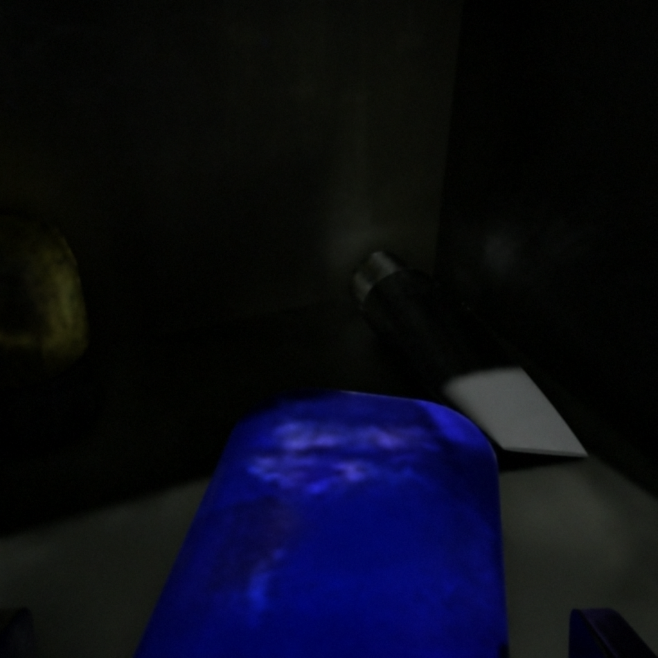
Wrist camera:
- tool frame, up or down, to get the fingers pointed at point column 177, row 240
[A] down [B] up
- [B] up
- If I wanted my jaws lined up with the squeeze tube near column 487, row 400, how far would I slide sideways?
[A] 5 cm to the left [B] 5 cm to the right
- [B] 5 cm to the right
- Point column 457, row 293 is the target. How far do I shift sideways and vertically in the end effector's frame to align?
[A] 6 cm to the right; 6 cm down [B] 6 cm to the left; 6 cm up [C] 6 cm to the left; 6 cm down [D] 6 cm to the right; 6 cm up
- [D] 6 cm to the right; 6 cm up
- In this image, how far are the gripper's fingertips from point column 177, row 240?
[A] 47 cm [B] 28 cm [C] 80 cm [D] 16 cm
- [D] 16 cm
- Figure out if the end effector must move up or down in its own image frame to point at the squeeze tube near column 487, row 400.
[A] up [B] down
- [A] up
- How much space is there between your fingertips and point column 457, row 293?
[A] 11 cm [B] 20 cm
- [B] 20 cm
